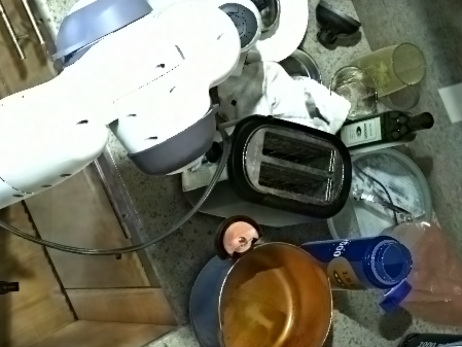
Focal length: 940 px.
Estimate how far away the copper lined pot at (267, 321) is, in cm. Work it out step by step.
True size: about 24.8 cm
Edge pixels: (198, 275), (329, 330)
Apparent size = sqrt((329 - 198)^2 + (330 - 275)^2) = 142 px
Distance = focal length * true size / apparent size = 940 * 24.8 / 142 = 164.2 cm
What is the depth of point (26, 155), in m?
0.983
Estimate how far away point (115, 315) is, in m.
2.012
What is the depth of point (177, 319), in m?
1.657
